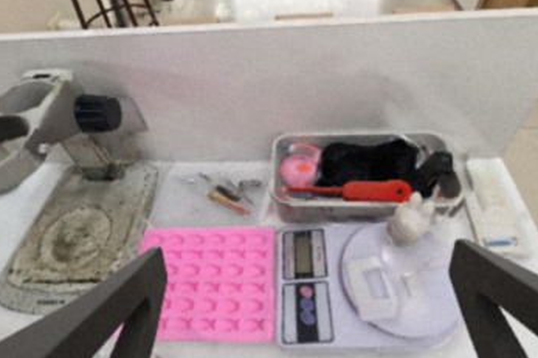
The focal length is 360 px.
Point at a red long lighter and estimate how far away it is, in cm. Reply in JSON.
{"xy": [382, 192], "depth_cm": 46.9}
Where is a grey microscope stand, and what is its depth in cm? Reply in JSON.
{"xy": [45, 258], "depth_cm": 48.7}
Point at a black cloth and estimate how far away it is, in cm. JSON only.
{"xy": [368, 158], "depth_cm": 50.7}
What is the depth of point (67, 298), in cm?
45.4
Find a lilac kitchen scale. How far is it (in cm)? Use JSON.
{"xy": [306, 258], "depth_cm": 46.1}
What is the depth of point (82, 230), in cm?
51.3
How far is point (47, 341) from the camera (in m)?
0.063
